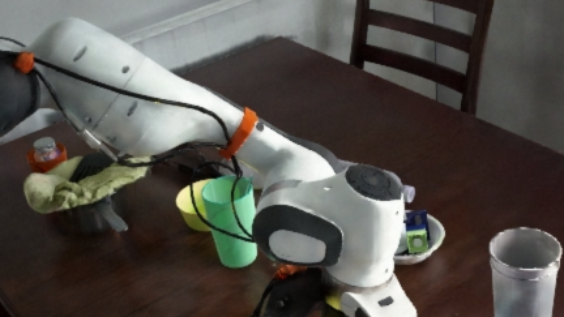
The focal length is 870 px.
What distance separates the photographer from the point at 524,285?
110.5 cm

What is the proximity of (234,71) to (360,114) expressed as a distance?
0.417 metres

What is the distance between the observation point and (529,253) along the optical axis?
1176 millimetres

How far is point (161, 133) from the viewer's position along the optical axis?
993 mm

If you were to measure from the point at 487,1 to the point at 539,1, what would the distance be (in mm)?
401

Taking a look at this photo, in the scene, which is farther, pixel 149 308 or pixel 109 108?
pixel 149 308

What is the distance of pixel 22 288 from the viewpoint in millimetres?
1509

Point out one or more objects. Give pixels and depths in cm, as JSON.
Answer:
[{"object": "tall cup", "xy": [535, 256], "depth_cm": 117.2}, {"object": "pot", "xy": [88, 223], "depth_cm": 160.7}, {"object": "light green cloth", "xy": [51, 191], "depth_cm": 159.7}]

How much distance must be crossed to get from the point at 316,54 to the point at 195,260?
853 mm

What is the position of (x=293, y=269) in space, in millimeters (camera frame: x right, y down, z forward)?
(14, 144, 1127)

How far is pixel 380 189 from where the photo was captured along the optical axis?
100.7cm

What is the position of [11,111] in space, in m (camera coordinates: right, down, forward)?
(-0.287, -0.050, 0.925)

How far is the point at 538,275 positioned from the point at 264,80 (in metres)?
1.135

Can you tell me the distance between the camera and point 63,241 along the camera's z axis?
63.72 inches

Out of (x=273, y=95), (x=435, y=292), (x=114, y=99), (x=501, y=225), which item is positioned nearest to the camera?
(x=114, y=99)

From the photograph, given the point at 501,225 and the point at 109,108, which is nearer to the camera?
the point at 109,108

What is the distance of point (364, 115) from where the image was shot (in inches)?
74.89

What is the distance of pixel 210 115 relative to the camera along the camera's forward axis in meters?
1.023
